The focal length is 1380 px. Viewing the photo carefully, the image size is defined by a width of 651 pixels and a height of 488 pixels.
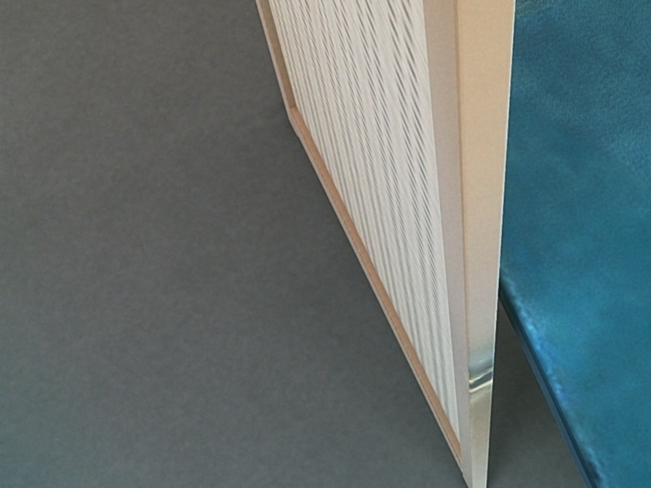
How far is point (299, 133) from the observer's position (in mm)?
1655

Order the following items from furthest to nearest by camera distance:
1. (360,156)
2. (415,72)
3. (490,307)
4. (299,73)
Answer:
1. (299,73)
2. (360,156)
3. (490,307)
4. (415,72)

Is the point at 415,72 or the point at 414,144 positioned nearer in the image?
the point at 415,72

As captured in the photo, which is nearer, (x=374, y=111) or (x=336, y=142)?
(x=374, y=111)

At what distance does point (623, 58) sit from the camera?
3.046ft

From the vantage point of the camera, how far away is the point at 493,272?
24.27 inches

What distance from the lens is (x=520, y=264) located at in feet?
2.908

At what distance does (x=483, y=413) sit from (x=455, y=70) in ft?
2.109

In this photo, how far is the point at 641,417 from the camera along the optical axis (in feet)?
2.796

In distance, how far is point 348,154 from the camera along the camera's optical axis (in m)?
1.239

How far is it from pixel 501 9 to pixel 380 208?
79.0cm

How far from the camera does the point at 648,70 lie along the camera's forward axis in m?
0.925

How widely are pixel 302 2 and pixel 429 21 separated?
26.50 inches

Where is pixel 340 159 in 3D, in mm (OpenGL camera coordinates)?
(15, 84, -1365)

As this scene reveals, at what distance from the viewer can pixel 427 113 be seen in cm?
58.7

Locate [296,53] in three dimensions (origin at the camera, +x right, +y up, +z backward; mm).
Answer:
(-28, 185, -1341)

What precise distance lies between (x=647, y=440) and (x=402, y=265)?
0.364m
